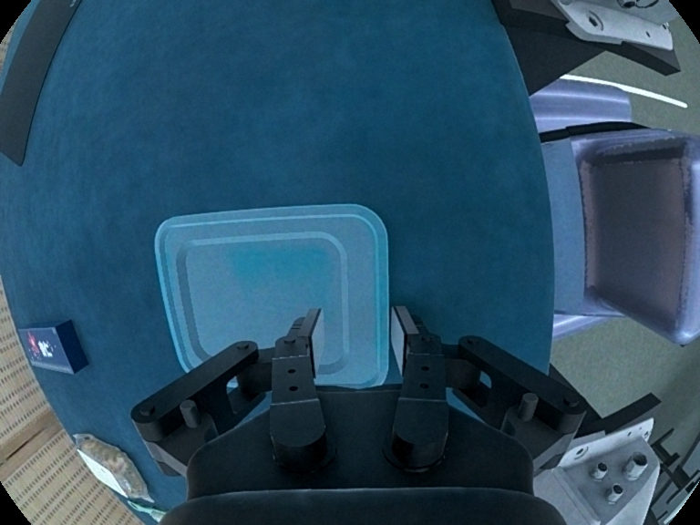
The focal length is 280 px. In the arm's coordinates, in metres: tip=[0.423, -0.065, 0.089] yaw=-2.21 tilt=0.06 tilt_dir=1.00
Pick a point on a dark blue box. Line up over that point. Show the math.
Dark blue box: at (41, 345)
Going straight down, the gripper lands at: (358, 323)
Gap right in the picture ~ -0.364 m
Gap up in the picture ~ -0.057 m
Picture right, in the arm's axes = (cos(yaw), sin(yaw)) = (cos(-2.21), sin(-2.21)) = (-0.597, -0.803)
Picture up, in the arm's axes = (-sin(yaw), cos(yaw)) = (0.803, -0.597)
Move = gap right * picture right + gap up * picture up = -0.364 * (-0.597, -0.803) + (-0.057) * (0.803, -0.597) = (0.172, 0.326) m
Goal = tip + move = (0.423, -0.065) + (0.172, 0.326) = (0.595, 0.261) m
Length of the move = sqrt(0.172**2 + 0.326**2) = 0.369 m
Lined up already (within 0.02 m)? 0.369 >= 0.02, so no
